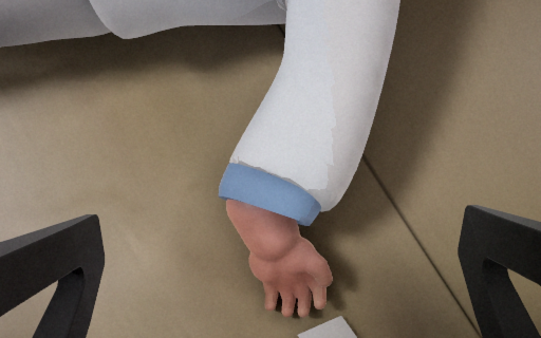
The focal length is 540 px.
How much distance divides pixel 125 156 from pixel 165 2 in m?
0.09

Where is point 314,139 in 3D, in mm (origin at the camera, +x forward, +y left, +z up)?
(229, -19, 12)

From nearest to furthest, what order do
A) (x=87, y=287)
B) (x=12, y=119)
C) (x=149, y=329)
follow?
(x=87, y=287) → (x=149, y=329) → (x=12, y=119)

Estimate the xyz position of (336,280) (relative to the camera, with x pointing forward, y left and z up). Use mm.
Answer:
(275, -34, -57)

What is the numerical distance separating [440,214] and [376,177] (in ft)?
0.12

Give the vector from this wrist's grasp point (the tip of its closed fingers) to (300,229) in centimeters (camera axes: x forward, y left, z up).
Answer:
(14.7, -1.3, -1.6)

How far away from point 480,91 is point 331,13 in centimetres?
11.5

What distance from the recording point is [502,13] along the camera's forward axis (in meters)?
0.30

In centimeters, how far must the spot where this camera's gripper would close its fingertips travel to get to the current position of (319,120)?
10.4

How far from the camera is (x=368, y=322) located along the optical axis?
10.68 inches

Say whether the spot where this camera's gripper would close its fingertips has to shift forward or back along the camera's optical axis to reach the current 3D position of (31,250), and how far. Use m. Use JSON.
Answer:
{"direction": "back", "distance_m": 0.037}

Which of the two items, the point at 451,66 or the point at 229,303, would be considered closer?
the point at 229,303

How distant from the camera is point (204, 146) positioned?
28.9cm

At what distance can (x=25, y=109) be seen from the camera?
294mm

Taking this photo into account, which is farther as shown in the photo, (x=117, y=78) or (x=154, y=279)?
(x=117, y=78)

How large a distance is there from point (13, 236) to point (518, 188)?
266 mm

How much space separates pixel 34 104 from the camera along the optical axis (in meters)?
0.29

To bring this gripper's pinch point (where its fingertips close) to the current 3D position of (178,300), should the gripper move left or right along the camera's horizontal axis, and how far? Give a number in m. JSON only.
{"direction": "left", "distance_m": 0.049}

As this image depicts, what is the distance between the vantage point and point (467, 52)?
0.982ft

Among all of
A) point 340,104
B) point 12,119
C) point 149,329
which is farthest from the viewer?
point 12,119

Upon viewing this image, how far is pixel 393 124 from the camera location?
0.956 ft

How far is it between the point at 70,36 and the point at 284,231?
0.462 feet

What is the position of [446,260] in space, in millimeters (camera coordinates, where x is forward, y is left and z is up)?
(277, -91, -47)

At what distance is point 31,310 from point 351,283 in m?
0.16

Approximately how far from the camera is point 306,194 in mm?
234

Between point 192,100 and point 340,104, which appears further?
point 192,100

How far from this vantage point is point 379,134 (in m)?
0.29
